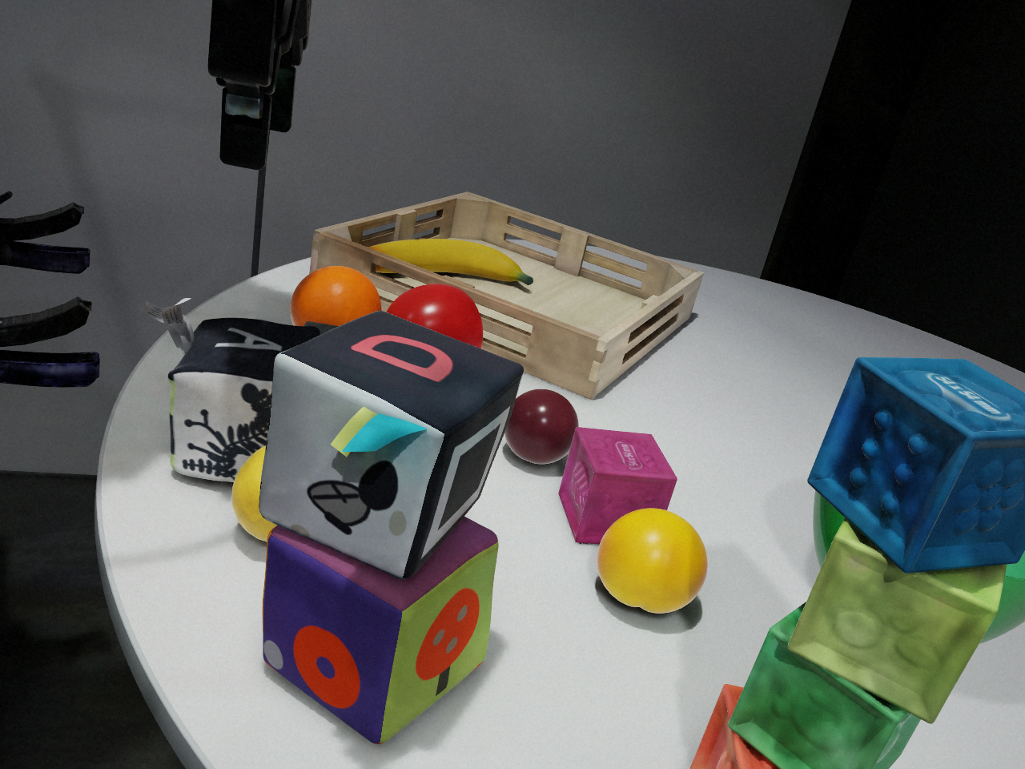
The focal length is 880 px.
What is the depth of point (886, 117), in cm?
166.0
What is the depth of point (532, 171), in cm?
157.0
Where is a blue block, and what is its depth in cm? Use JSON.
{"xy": [944, 496], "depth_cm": 27.5}
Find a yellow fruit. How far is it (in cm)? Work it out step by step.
Pixel: (629, 557)
Edges: (599, 543), (706, 575)
Apparent size = sqrt((706 - 599)^2 + (575 - 543)^2) = 112 px
Physical size: about 6.1 cm
Depth = focal length * physical size / apparent size = 880 * 6.1 / 112 = 47.9 cm
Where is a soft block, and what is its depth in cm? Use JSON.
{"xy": [386, 630], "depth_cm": 35.2}
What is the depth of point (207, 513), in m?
0.502
